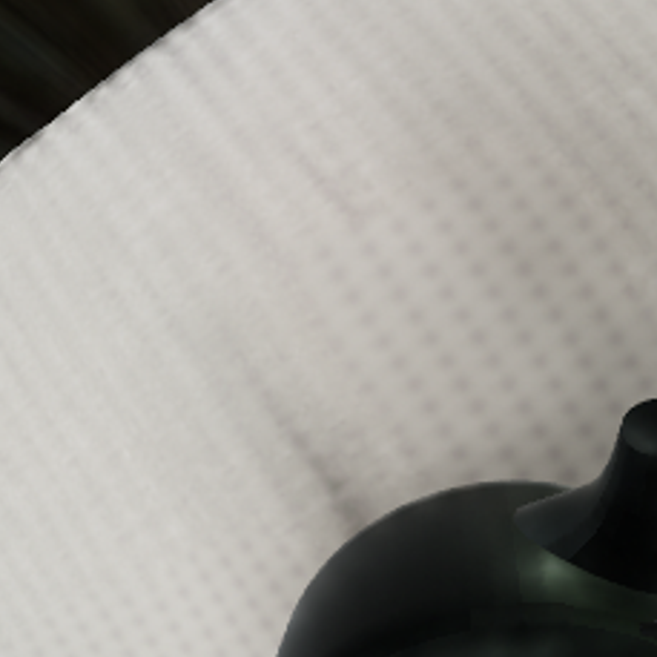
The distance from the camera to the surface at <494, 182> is 7.5 inches.
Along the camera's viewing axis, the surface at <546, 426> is 7.2 inches out.
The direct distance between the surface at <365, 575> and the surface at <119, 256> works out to 5.5 inches.
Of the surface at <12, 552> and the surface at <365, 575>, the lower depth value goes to the surface at <365, 575>.
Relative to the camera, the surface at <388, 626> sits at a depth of 3.4 inches.
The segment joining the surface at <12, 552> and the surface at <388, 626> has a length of 6.8 inches.
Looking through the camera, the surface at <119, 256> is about 8.3 inches away.
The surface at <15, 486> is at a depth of 8.3 inches.
